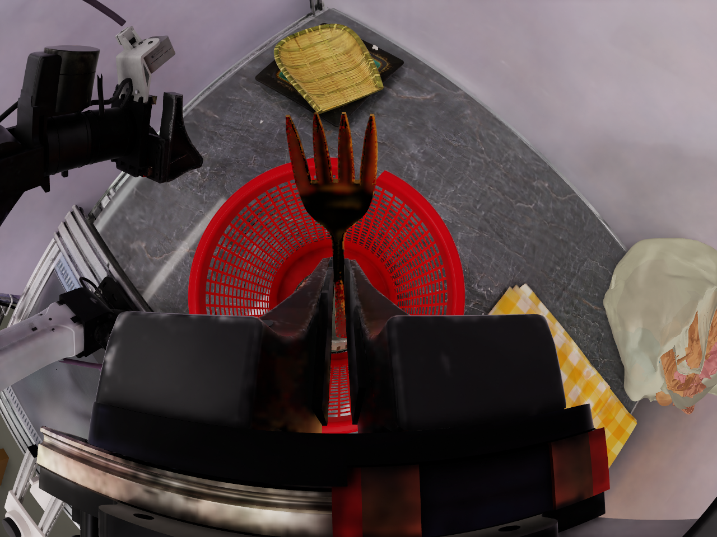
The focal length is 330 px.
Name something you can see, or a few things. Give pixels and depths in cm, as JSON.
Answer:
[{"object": "fork", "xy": [350, 206], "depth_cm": 10.8}, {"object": "red trash bin", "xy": [322, 249], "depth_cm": 50.4}, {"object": "woven tray", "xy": [333, 60], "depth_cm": 54.6}, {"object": "trash bag", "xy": [664, 314], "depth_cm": 35.1}]

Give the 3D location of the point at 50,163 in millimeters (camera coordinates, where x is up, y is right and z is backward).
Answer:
(93, -272, -187)

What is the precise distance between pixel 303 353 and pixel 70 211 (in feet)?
2.498

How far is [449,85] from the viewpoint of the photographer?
0.568 m

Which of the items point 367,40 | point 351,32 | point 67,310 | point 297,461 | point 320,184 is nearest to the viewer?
point 297,461

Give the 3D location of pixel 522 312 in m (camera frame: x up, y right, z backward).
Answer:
(-0.073, 0.273, -0.497)

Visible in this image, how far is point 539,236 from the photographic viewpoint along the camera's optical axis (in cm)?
52.7

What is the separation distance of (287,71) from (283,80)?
0.028 meters

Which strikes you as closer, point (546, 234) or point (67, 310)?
point (67, 310)

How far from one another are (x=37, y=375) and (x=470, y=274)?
0.915 meters

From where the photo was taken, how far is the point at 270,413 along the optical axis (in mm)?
38

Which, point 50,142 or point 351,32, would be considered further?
point 351,32

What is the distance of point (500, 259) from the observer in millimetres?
518

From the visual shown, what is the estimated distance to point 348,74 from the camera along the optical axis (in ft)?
1.775

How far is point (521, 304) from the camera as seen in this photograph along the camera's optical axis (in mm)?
498

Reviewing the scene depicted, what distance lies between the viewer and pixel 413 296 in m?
0.389

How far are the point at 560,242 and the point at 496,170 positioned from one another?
18.0 cm

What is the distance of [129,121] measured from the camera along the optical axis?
25.6 centimetres
